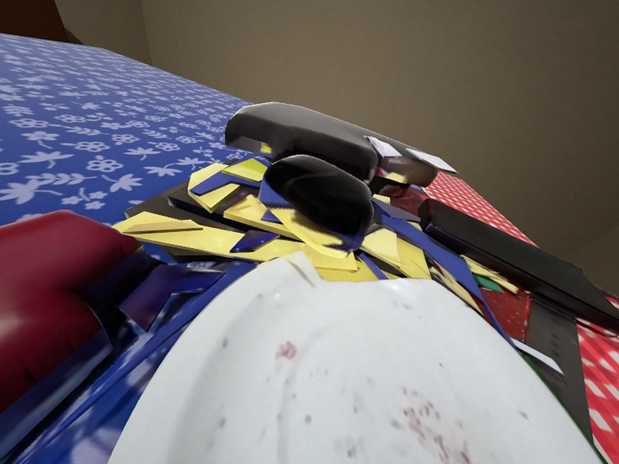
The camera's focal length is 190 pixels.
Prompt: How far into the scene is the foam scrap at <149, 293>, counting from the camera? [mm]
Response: 83 mm

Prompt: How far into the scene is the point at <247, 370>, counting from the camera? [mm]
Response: 68 mm

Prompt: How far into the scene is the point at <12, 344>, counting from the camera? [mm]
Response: 48 mm

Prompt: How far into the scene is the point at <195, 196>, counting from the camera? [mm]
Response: 118 mm

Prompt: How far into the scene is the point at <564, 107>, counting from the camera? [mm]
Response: 1088 mm

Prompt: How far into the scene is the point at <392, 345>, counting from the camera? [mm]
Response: 93 mm

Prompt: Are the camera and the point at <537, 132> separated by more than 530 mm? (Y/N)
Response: Y

